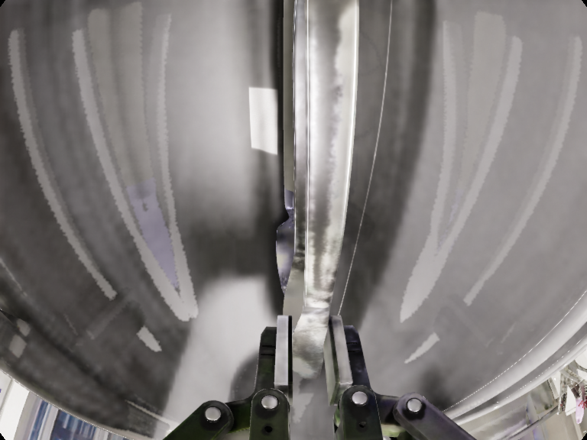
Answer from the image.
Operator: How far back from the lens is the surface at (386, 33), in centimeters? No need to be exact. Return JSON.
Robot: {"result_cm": 7}
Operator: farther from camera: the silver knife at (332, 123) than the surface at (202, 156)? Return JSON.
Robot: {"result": false}
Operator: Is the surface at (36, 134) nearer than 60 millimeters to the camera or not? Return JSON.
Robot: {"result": true}
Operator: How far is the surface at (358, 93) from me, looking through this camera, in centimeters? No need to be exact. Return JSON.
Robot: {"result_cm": 9}
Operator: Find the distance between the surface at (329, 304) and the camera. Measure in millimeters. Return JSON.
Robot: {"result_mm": 87}
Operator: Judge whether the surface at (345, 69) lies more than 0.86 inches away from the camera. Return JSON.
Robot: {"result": true}
